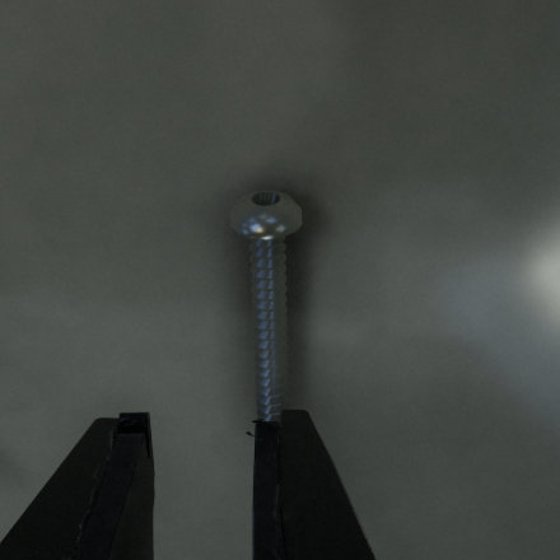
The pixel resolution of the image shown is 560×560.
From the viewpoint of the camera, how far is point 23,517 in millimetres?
86

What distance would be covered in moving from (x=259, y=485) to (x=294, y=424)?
0.01 meters

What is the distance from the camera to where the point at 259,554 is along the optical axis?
7.8 centimetres

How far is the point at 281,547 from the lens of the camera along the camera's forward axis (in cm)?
7.9

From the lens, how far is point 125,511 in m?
0.09

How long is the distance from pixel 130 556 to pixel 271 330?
0.04 m

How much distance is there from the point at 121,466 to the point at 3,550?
0.02 meters

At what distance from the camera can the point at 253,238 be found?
0.12m

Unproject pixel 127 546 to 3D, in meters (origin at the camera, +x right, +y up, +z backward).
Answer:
(-0.013, -0.022, -0.090)

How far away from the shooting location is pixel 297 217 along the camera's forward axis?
0.12 metres

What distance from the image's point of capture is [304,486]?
0.293 ft

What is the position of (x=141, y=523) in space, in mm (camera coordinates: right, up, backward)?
(-13, -22, -99)

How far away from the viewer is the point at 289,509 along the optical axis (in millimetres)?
85

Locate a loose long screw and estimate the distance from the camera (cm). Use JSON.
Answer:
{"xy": [252, 211], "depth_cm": 11.8}
